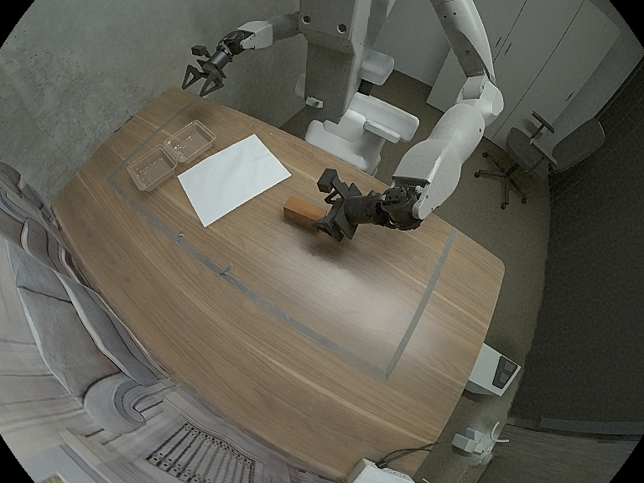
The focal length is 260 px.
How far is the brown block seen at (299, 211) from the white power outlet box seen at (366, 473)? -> roughly 0.620 m
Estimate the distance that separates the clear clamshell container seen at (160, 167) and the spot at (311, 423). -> roughly 0.832 m
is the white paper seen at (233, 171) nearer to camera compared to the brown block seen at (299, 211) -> no
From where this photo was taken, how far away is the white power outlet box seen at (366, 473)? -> roughly 0.385 m
